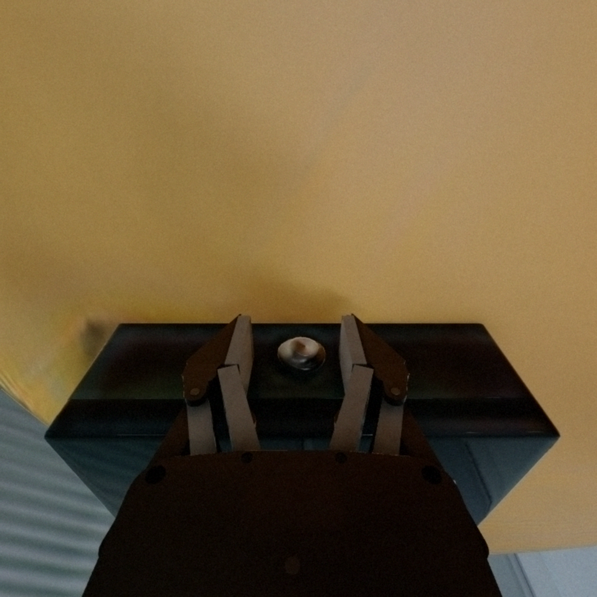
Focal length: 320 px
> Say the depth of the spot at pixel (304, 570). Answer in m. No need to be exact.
The spot at pixel (304, 570) lies at roughly 0.06 meters from the camera.
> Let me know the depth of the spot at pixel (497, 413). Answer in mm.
The spot at pixel (497, 413) appears at a camera distance of 155 millimeters.
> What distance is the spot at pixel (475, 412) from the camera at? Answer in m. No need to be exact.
The range from the camera to the spot at pixel (475, 412) is 0.16 meters.
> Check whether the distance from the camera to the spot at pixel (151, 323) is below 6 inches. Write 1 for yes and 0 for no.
0
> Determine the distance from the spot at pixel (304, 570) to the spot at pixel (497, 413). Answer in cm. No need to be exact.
Taking depth into account, the spot at pixel (304, 570) and the spot at pixel (497, 413) are 13 centimeters apart.
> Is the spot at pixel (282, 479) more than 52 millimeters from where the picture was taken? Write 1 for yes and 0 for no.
1
